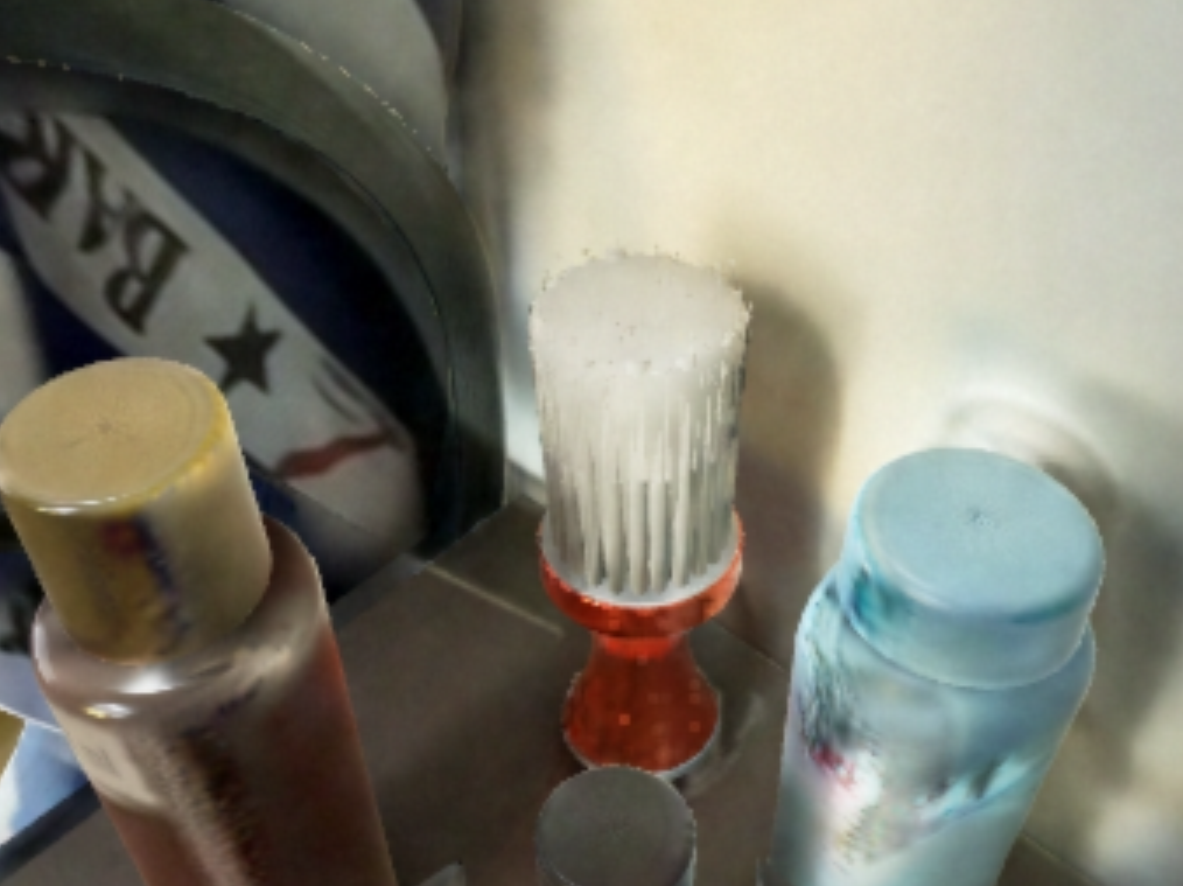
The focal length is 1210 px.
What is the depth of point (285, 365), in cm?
35.3
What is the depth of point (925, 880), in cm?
25.4
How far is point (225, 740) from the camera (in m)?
0.221
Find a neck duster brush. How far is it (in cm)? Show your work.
Position in the image: (610, 541)
Edge pixels: (546, 505), (734, 513)
Size in the image = √((734 − 546)² + (513 − 505)²) = 188 px
True size ≈ 4.7 cm
Distance = focal length × true size / size in the image = 1210 × 4.7 / 188 = 30.2 cm
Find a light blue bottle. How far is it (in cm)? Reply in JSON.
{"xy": [953, 782], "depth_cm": 22.7}
